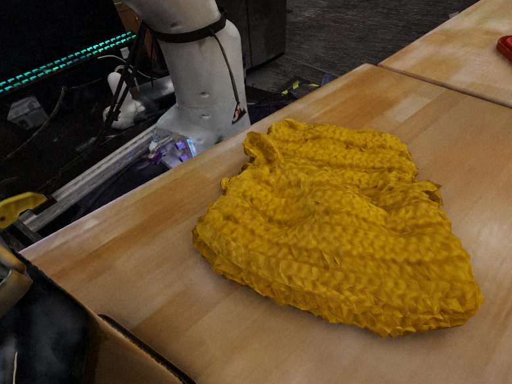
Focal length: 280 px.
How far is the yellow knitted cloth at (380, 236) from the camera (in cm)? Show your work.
True size ≈ 17.0 cm
Opposite edges: (222, 178), (471, 269)
Size in pixels = √((471 − 222)² + (269 − 178)²) = 265 px
Distance from the camera = focal length × true size ÷ size in pixels = 280 × 17.0 ÷ 265 = 18.0 cm
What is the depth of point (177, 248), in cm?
22.9
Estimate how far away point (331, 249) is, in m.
0.175
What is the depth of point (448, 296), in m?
0.151
